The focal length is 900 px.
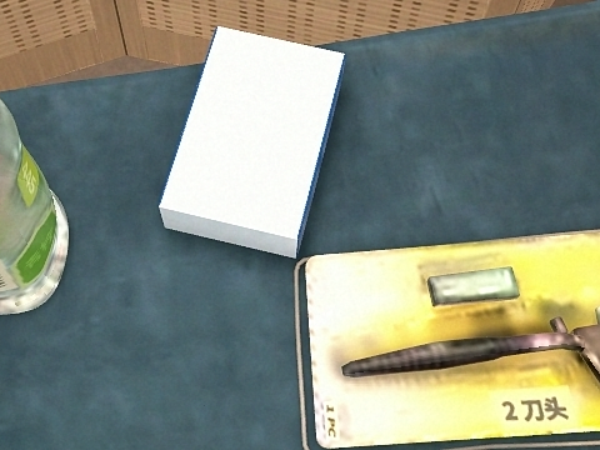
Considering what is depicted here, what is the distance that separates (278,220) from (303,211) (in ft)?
0.040

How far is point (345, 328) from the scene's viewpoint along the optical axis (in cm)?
41.1

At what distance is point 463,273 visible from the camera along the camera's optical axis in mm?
417

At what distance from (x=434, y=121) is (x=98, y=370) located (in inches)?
8.11

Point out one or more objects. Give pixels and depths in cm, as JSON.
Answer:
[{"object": "razor", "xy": [571, 328], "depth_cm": 41.5}]

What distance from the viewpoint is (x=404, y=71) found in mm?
469

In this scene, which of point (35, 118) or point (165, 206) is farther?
point (35, 118)

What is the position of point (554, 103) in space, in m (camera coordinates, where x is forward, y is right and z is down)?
(0.465, 0.131, -0.063)

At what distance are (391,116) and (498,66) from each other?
65 millimetres

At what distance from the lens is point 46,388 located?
1.311ft

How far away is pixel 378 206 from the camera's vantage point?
1.442ft

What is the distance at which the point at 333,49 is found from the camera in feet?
1.551

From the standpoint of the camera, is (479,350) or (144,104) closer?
(479,350)

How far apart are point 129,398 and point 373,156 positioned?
16.6 centimetres

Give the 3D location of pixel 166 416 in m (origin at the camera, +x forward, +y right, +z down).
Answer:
(0.397, -0.059, 0.085)

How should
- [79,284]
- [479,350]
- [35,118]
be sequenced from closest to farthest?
[479,350]
[79,284]
[35,118]

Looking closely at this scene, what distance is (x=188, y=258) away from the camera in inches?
16.76

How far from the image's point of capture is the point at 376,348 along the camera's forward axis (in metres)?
0.408
